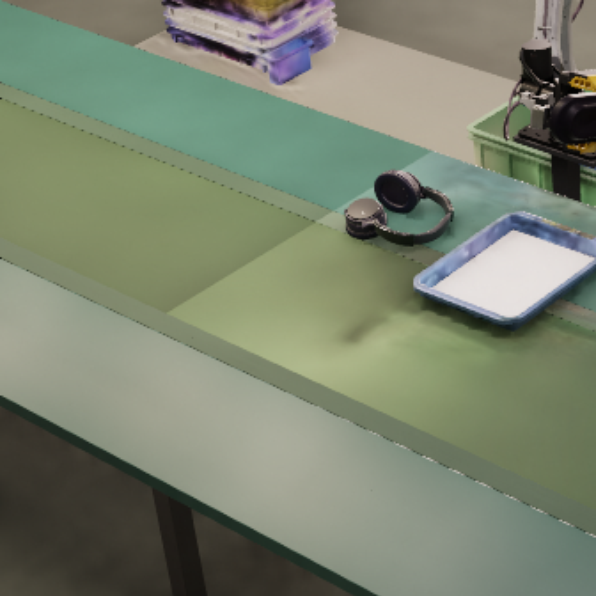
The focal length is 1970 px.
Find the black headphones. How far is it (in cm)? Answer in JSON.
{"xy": [399, 194], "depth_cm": 387.0}
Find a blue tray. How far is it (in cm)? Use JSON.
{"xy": [442, 270], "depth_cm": 366.0}
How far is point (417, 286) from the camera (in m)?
3.589
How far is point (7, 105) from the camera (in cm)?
441.8
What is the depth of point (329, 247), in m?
3.795
